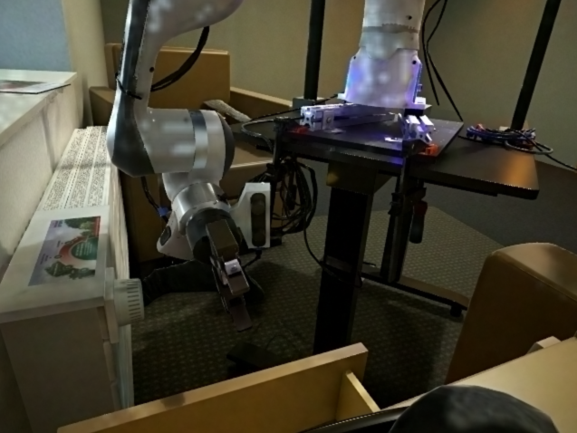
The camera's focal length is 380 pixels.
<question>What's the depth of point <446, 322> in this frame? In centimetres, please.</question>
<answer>144.7 centimetres</answer>
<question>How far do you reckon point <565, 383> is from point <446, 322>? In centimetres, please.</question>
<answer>132.0 centimetres</answer>
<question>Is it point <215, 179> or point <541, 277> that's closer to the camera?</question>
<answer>point <541, 277></answer>
